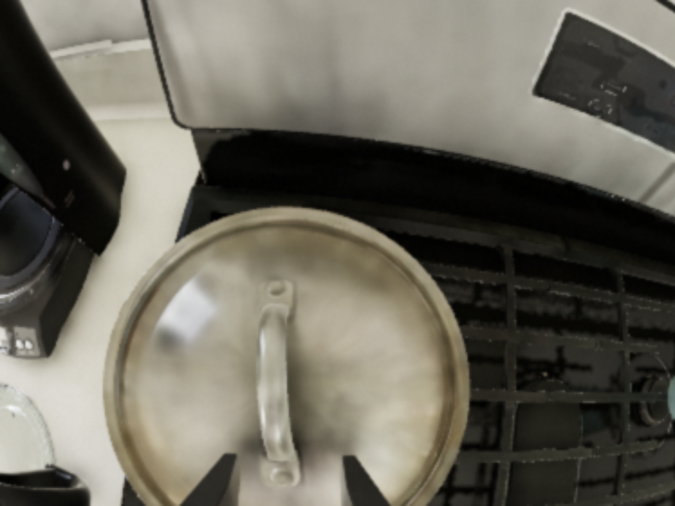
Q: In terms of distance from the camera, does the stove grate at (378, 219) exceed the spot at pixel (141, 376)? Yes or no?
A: Yes.
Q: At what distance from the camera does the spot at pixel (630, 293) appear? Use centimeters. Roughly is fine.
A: 36 centimeters.
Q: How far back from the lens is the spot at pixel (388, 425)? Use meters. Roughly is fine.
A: 0.17 meters.
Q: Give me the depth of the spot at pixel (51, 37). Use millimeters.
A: 312 millimeters.
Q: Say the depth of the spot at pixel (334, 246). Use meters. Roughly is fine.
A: 0.21 meters.
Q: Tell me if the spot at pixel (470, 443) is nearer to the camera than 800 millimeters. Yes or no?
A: Yes.
